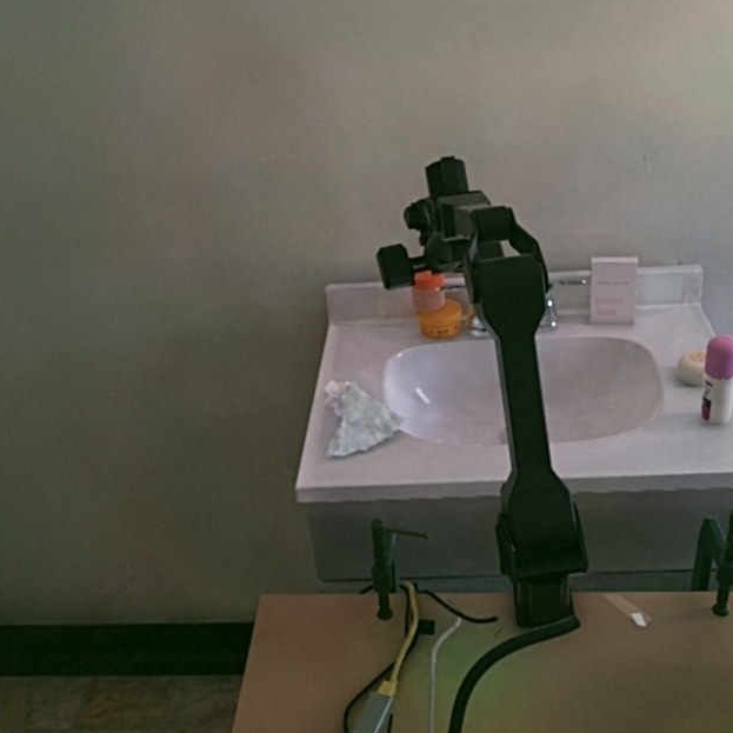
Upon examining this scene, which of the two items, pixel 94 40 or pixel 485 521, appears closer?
pixel 485 521

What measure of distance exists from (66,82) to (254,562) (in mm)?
995

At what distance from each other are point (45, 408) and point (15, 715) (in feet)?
2.377

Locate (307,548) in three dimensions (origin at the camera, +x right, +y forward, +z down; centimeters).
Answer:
(-11.8, 192.1, 36.8)

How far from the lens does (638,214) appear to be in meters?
1.504

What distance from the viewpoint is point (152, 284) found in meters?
1.628

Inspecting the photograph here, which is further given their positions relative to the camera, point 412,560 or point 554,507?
point 412,560

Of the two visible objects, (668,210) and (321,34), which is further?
(668,210)

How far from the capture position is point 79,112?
4.864 ft

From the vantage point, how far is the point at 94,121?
1.488m

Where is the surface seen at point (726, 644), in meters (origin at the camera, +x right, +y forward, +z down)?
(0.386, 1.014, 0.298)

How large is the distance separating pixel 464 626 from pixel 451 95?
0.785 metres

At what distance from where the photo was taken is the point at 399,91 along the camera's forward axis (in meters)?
1.429

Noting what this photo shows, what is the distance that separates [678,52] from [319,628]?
3.123ft

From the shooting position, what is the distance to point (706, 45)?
1.366m

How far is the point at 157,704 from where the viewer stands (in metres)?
2.024

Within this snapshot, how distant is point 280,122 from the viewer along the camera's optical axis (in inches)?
57.69
